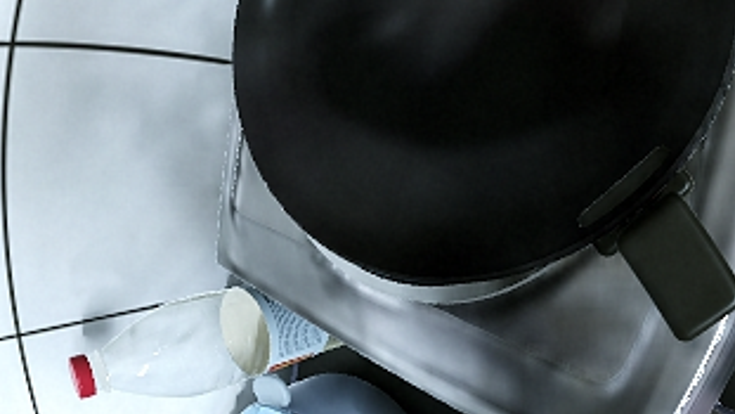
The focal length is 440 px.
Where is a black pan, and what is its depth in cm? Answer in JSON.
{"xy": [436, 41], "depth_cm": 13.8}
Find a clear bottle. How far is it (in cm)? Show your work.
Location: (235, 318)
Endpoints: (196, 293), (227, 387)
Size in pixels = √((227 - 196)² + (387 - 293)²) = 99 px
Actual size ≈ 7.3 cm
Depth = focal length × actual size / size in pixels = 440 × 7.3 / 99 = 32.4 cm
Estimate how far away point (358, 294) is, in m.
0.232
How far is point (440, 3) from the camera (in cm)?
13.3
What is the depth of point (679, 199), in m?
0.084
